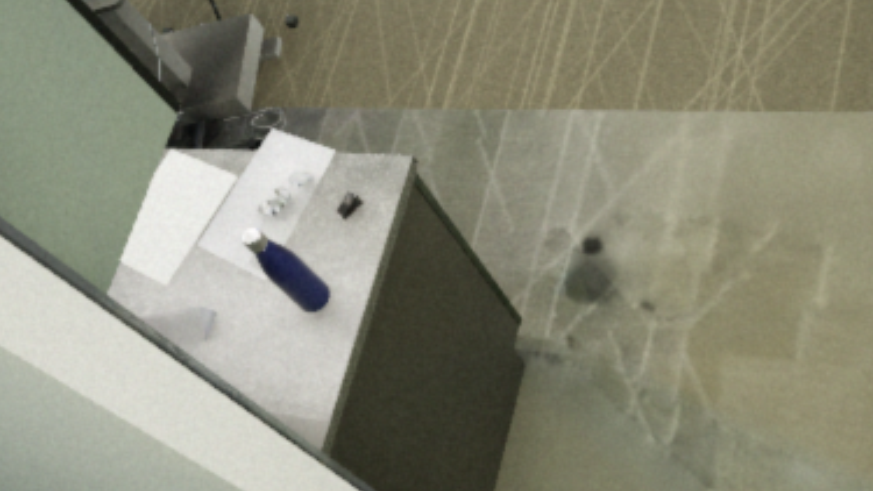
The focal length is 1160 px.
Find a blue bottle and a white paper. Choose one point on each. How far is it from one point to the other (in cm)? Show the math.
Blue bottle: at (306, 296), depth ≈ 221.0 cm
White paper: at (236, 215), depth ≈ 246.3 cm
Offset in the image plane ≈ 23.1 cm
Depth offset = 246.3 - 221.0 = 25.3 cm
Straight-line distance = √(offset in the image plane² + depth offset²) = √(23.1² + 25.3²) = 34.3 cm
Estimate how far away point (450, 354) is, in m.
2.586
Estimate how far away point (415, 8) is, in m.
3.700
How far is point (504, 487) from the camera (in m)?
2.871
